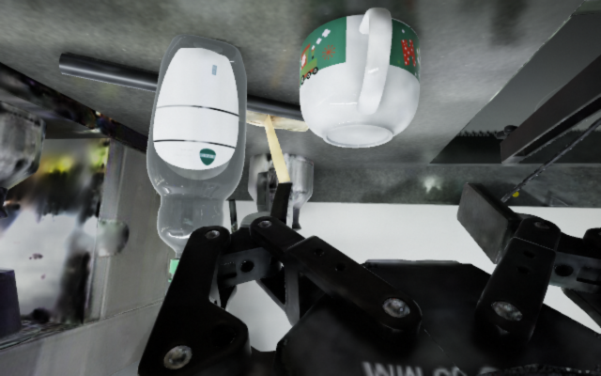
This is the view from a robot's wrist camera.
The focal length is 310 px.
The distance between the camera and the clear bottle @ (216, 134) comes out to 28.7 cm.
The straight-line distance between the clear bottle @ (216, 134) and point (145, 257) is 46.2 cm.
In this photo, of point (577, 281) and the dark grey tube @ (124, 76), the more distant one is the dark grey tube @ (124, 76).
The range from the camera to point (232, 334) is 7.5 cm.
